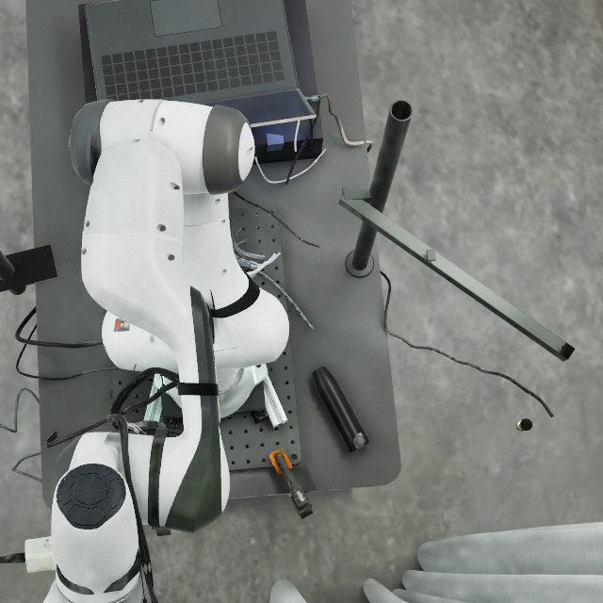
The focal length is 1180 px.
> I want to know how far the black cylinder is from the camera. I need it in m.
1.95 m
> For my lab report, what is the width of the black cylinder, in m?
0.04 m
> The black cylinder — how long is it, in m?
0.15 m
